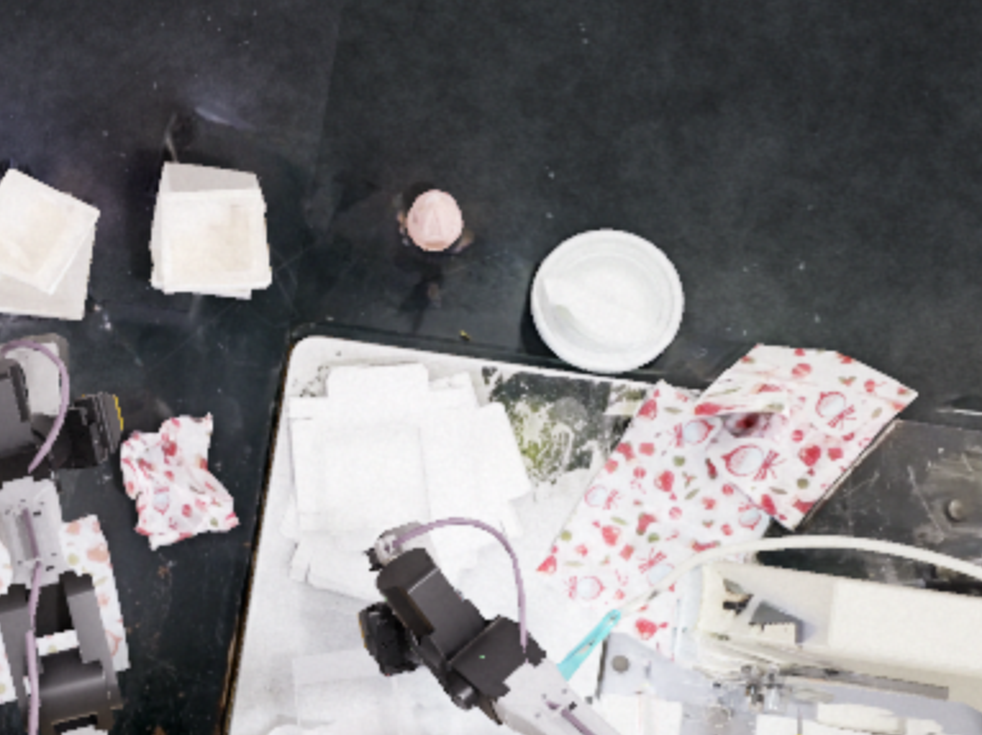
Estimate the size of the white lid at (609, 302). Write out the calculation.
Real span: about 15.2 cm
Opposite edges: (530, 302), (682, 302)
Apparent span = 682 - 530 = 152 px
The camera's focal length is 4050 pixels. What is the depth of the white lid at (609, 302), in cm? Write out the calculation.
Depth = focal length * real span / apparent span = 4050 * 15.2 / 152 = 405.0 cm
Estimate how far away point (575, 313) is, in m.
4.102
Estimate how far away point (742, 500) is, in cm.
401.2
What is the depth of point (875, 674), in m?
3.763
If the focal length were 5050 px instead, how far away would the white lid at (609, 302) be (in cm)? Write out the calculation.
Depth = focal length * real span / apparent span = 5050 * 15.2 / 152 = 505.0 cm
